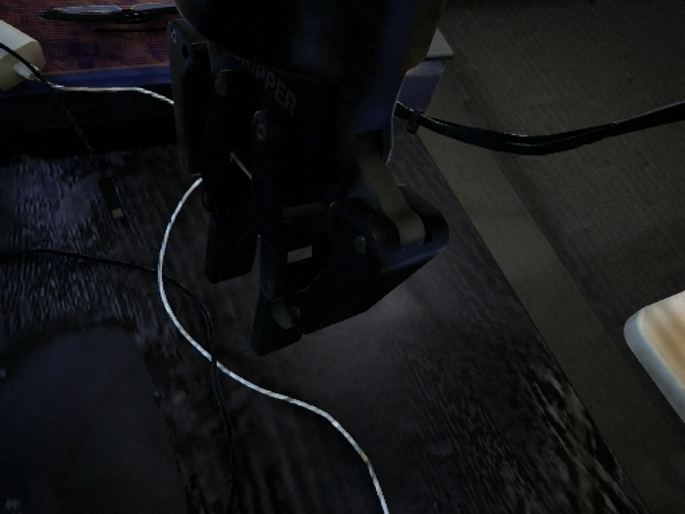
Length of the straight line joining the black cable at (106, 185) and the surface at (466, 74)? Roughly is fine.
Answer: 160 cm
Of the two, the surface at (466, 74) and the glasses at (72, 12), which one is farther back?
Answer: the surface at (466, 74)
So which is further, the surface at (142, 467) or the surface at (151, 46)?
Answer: the surface at (151, 46)
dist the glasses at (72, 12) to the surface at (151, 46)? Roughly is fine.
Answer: 6 cm
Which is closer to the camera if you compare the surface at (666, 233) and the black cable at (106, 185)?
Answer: the black cable at (106, 185)
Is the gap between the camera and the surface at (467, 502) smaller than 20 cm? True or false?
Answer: false
